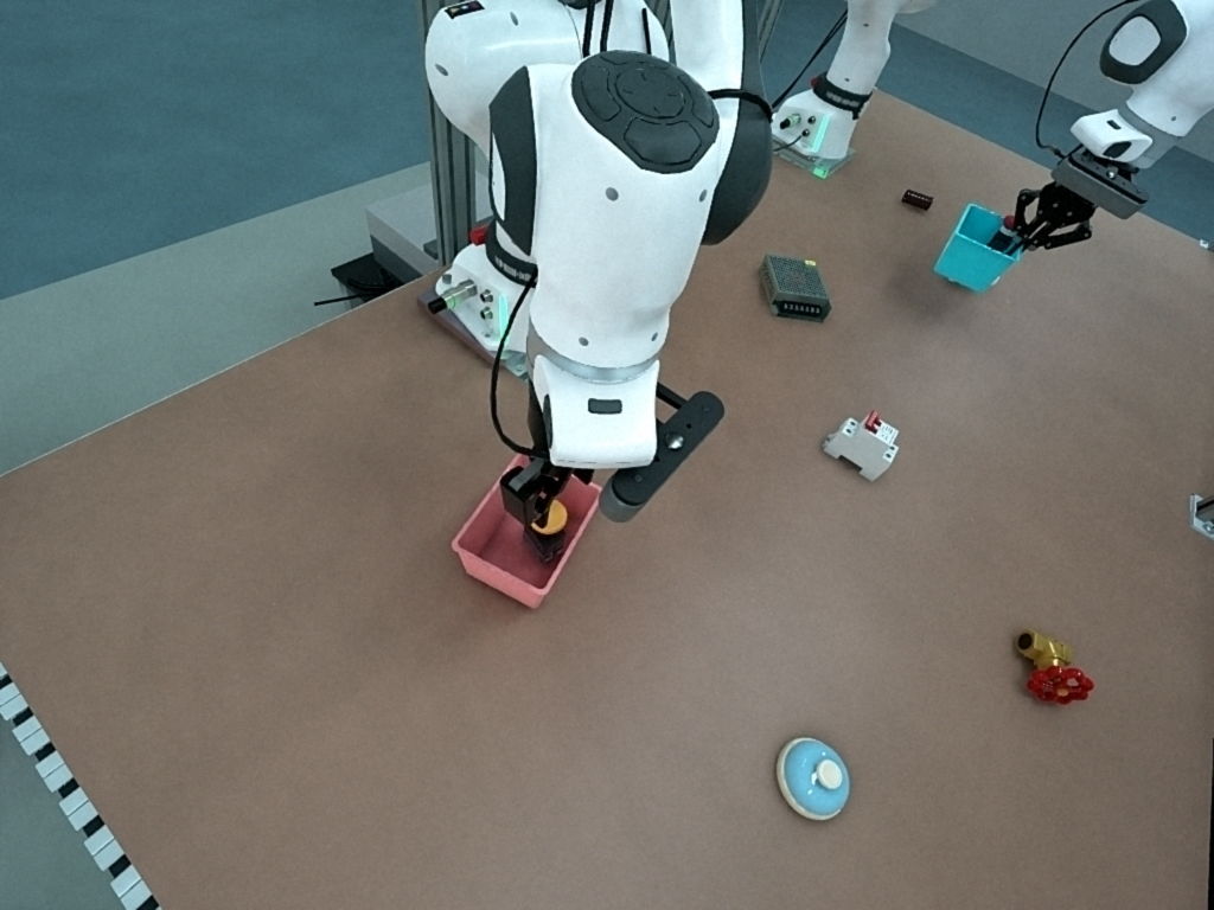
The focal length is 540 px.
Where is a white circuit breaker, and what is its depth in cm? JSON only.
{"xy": [875, 444], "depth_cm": 73.9}
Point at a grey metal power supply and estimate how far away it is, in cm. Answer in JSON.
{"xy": [806, 302], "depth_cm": 96.6}
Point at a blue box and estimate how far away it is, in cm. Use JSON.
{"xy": [957, 266], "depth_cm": 94.0}
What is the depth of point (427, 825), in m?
0.463
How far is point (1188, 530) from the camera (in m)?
0.840
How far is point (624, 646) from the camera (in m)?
0.581
